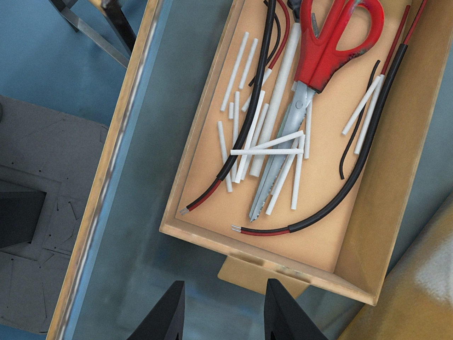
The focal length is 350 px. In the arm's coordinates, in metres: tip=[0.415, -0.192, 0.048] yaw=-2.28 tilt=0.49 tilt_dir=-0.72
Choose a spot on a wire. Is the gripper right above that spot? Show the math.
Wire: pixel (268, 22)
Going straight down, the gripper lands at: (222, 248)
Offset right in the image ~ 0.027 m
Offset up in the image ~ 0.155 m
Image right, in the arm's axes = (cos(yaw), sin(yaw)) = (cos(-2.28), sin(-2.28)) = (-0.651, -0.759)
Image up, in the arm's axes = (-sin(yaw), cos(yaw)) = (0.759, -0.651)
Move = offset right * image right + offset up * image up = 0.027 * (-0.651, -0.759) + 0.155 * (0.759, -0.651) = (0.100, -0.121) m
Goal = tip + move = (0.415, -0.192) + (0.100, -0.121) = (0.515, -0.313) m
Length of the move = sqrt(0.100**2 + (-0.121)**2) = 0.157 m
Lined up (within 0.02 m)? 0.157 >= 0.02, so no
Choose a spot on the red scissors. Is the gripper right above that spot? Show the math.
Red scissors: pixel (314, 61)
Going straight down, the gripper lands at: (222, 248)
Offset right in the image ~ 0.059 m
Offset up in the image ~ 0.125 m
Image right, in the arm's axes = (cos(yaw), sin(yaw)) = (cos(-2.28), sin(-2.28)) = (-0.651, -0.759)
Image up, in the arm's axes = (-sin(yaw), cos(yaw)) = (0.759, -0.651)
Move = offset right * image right + offset up * image up = 0.059 * (-0.651, -0.759) + 0.125 * (0.759, -0.651) = (0.056, -0.126) m
Goal = tip + move = (0.415, -0.192) + (0.056, -0.126) = (0.471, -0.318) m
Length of the move = sqrt(0.056**2 + (-0.126)**2) = 0.138 m
Lined up (within 0.02 m)? 0.138 >= 0.02, so no
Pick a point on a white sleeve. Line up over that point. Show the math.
White sleeve: pixel (359, 111)
Going straight down, the gripper lands at: (222, 248)
Offset right in the image ~ 0.095 m
Offset up in the image ~ 0.093 m
Image right, in the arm's axes = (cos(yaw), sin(yaw)) = (cos(-2.28), sin(-2.28)) = (-0.651, -0.759)
Image up, in the arm's axes = (-sin(yaw), cos(yaw)) = (0.759, -0.651)
Move = offset right * image right + offset up * image up = 0.095 * (-0.651, -0.759) + 0.093 * (0.759, -0.651) = (0.009, -0.133) m
Goal = tip + move = (0.415, -0.192) + (0.009, -0.133) = (0.424, -0.325) m
Length of the move = sqrt(0.009**2 + (-0.133)**2) = 0.133 m
Already lined up (within 0.02 m)? 0.133 >= 0.02, so no
